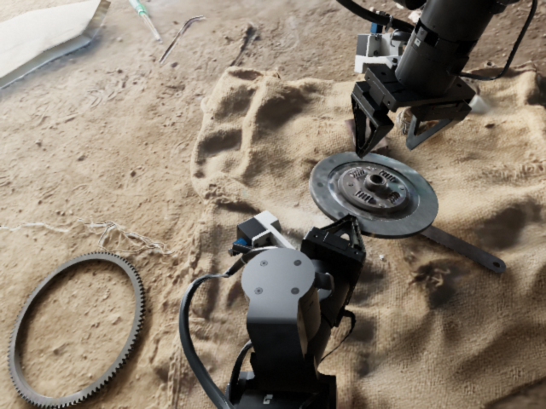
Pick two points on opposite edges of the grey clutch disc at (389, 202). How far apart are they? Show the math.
Physical size ≈ 17.7 cm
Edge pixels: (314, 167), (432, 222)
Size in the image = √((432 - 314)² + (222 - 167)²) = 130 px
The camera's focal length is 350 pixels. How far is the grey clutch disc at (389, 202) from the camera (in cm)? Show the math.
Depth = focal length · physical size / size in the image = 350 · 17.7 / 130 = 47.7 cm
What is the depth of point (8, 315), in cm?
63.2
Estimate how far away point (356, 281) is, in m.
0.371
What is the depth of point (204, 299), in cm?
54.5
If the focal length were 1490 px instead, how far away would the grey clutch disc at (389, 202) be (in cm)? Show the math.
Depth = focal length · physical size / size in the image = 1490 · 17.7 / 130 = 202.9 cm
